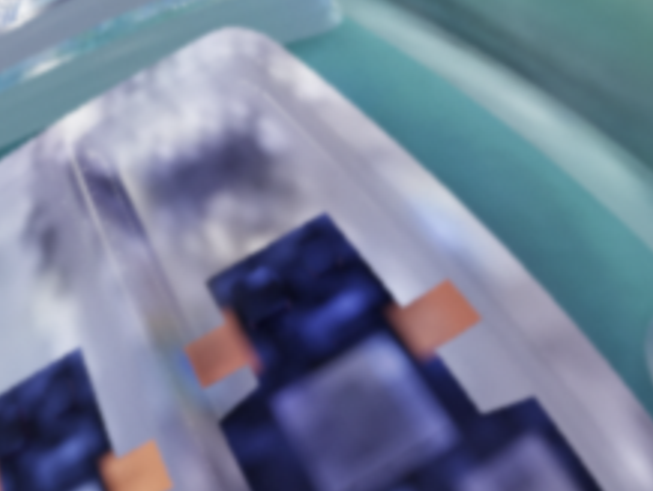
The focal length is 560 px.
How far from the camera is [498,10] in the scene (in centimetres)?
24.8

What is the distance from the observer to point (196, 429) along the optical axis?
94 mm

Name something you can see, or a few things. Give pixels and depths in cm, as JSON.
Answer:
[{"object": "plastic tray", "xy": [142, 205], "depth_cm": 13.8}]

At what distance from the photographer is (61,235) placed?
139 millimetres

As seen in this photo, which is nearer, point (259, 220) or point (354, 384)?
point (354, 384)

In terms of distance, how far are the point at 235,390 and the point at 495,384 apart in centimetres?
4.8

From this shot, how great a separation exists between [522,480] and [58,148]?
150mm

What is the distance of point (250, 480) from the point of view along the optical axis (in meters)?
0.090

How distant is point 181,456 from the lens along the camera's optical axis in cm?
9.1

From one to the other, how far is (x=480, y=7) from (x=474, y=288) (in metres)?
0.199

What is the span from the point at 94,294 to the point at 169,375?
0.036 metres

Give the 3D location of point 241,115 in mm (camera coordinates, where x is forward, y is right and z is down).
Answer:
(152, -23, -36)

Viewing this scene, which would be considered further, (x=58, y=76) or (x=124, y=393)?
(x=58, y=76)

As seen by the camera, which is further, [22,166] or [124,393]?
[22,166]

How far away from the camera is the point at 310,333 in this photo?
106 millimetres

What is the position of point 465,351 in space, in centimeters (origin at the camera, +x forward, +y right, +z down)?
(9.9, 2.6, 1.9)

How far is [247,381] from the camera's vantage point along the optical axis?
10.3 centimetres

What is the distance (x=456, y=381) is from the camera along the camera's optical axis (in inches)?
3.74
